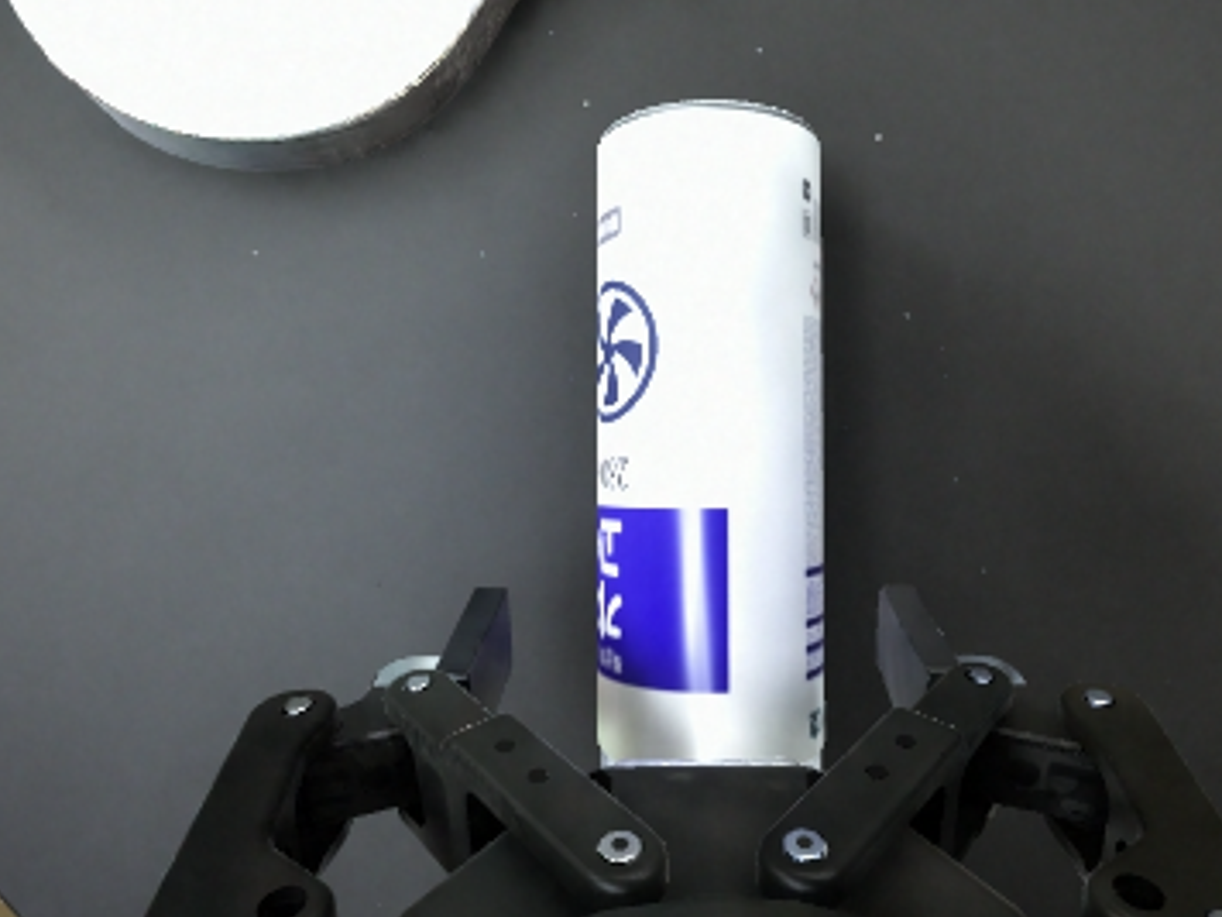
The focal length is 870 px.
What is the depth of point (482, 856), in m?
0.119
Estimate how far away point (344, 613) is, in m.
0.263
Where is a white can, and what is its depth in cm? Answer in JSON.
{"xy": [691, 489], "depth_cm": 20.5}
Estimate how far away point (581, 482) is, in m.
0.265
